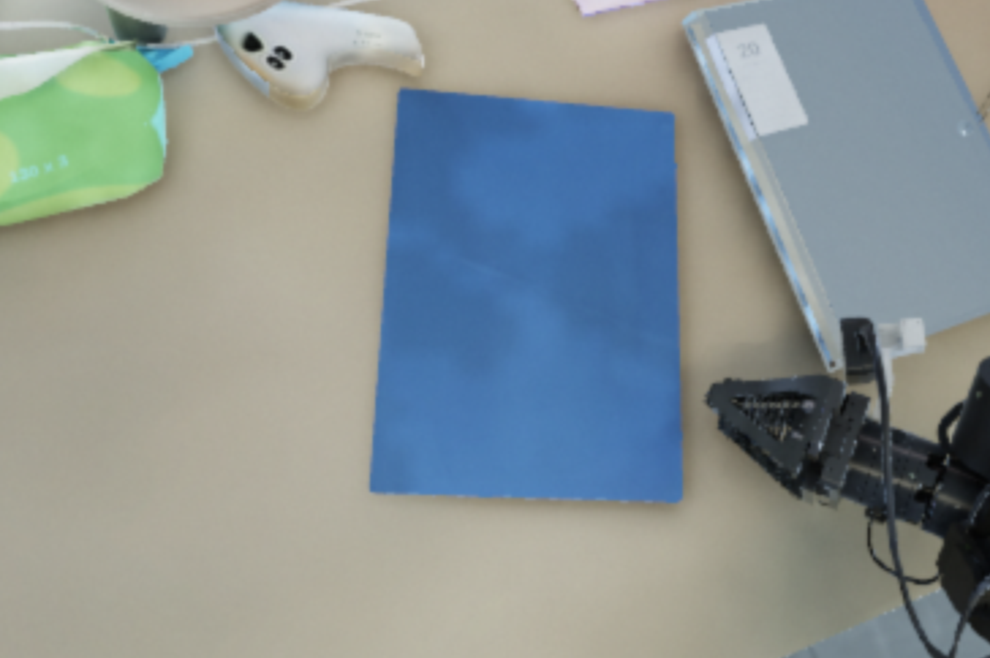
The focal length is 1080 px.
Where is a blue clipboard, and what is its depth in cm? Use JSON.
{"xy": [520, 403], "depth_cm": 79.2}
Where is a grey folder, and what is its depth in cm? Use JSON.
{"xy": [877, 99], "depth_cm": 91.3}
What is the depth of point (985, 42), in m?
1.001
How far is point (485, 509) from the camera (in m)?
0.770
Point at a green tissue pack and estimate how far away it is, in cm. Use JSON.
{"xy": [107, 148], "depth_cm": 74.4}
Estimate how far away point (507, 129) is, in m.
0.861
